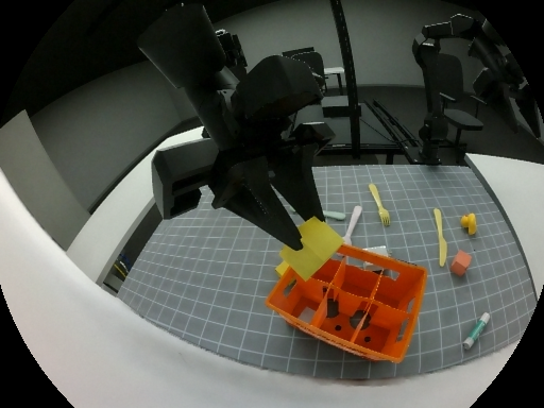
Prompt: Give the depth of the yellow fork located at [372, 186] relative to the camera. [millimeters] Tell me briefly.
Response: The yellow fork located at [372, 186] sits about 517 millimeters away.

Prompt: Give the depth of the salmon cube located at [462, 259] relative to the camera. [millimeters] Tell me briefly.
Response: The salmon cube located at [462, 259] sits about 252 millimeters away.

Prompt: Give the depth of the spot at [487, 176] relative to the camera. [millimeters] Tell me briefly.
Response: The spot at [487, 176] sits about 391 millimeters away.

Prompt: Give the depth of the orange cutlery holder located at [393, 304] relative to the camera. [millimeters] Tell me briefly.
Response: The orange cutlery holder located at [393, 304] sits about 282 millimeters away.

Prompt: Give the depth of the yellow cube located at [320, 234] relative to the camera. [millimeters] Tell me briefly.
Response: The yellow cube located at [320, 234] sits about 153 millimeters away.

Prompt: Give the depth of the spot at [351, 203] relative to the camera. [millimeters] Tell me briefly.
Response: The spot at [351, 203] sits about 503 millimeters away.

